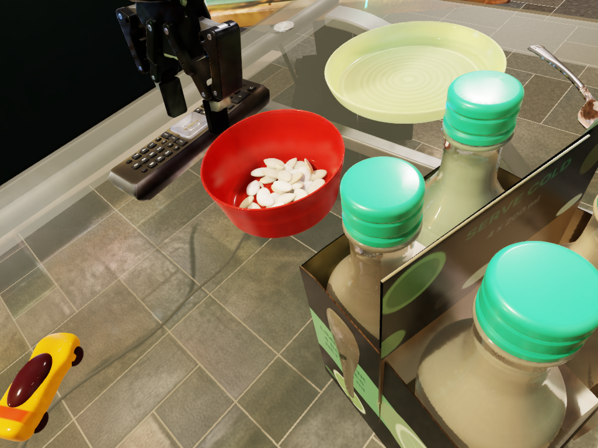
Input: The surface at x=329, y=191 is how far from the camera (centimetres)? No need to be exact.
Output: 31 cm
Input: The small toy at pixel x=54, y=359 is how far from the camera (centimetres)? No need to be exact.
Output: 27 cm
Input: The green plate at pixel x=377, y=90 is how far from the camera (centimetres)? No need to be exact.
Output: 44 cm
Input: The spoon at pixel x=585, y=114 is how far from the camera (centimetres)? No need to be exact.
Output: 36 cm
Input: The surface at x=260, y=106 is how far from the camera (centimetres)? No need to be exact.
Output: 45 cm
Input: The surface at x=452, y=277 is how far from the camera (centimetres)? No need to be exact.
Output: 13 cm
Input: For this image, determine the depth of the red bowl at pixel x=277, y=133. Measure in centimetres. No need to be exact.
Output: 37 cm
Input: Can you see whether the surface at x=227, y=207 or the surface at x=490, y=51 is farther from the camera?
Output: the surface at x=490, y=51
